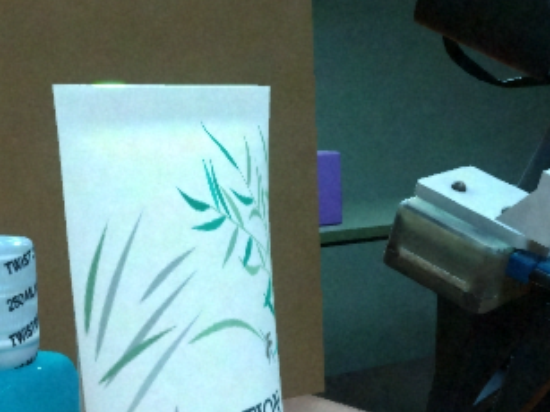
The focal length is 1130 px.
### How far is the spot at <484, 208> from me, looking through this camera?
0.387 m

### Which one is closer up, the white lotion tube @ <137, 169> or the spot at <56, 60>?
The white lotion tube @ <137, 169>

### How far away does the spot at <138, 11> sit from the point where this was shot?
1.095 m

### Where along the depth axis is the spot at <129, 287>, counting from the camera?
0.206 m

### what is distance of the spot at <140, 230> to the camera
0.208 m

